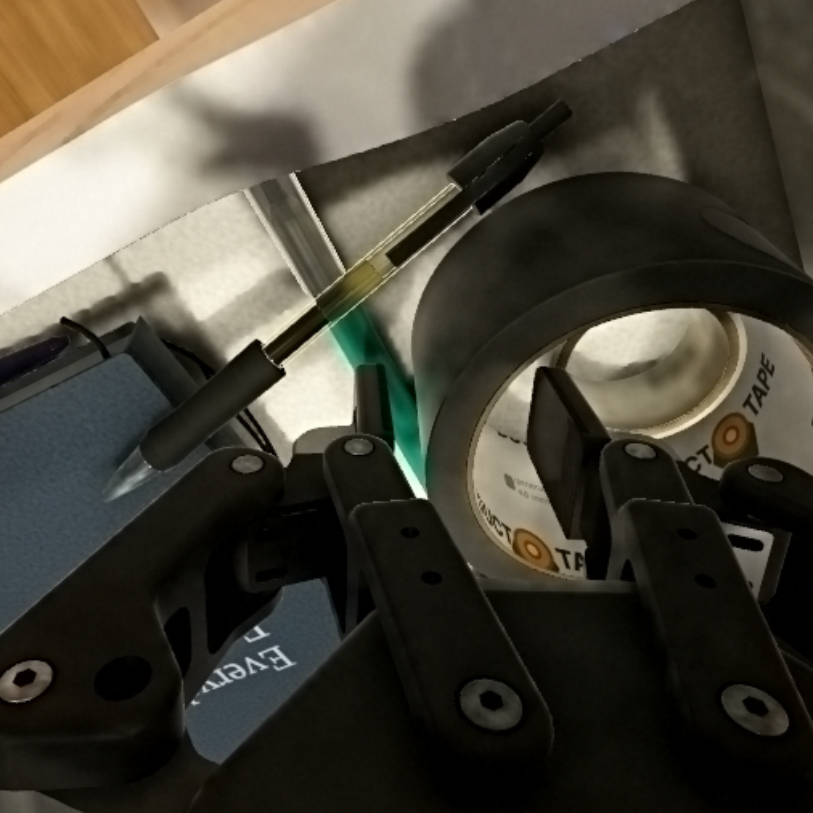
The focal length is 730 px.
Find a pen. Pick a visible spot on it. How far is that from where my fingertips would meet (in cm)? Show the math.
Where the fingertips would meet: pixel (455, 401), depth ≈ 17.1 cm
Pen: pixel (220, 399), depth ≈ 17.1 cm
Ahead = object depth − fingertip depth = 17.1 − 17.1 = 0.0 cm
Right of the fingertips ≈ -5.4 cm
Down from the fingertips ≈ 0.0 cm
Total distance = √(ahead² + right² + down²) = √(0.0² + (-5.4)² + 0.0²) = 5.4 cm
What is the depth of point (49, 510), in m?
0.195
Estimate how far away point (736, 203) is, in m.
0.182
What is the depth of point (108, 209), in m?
0.105
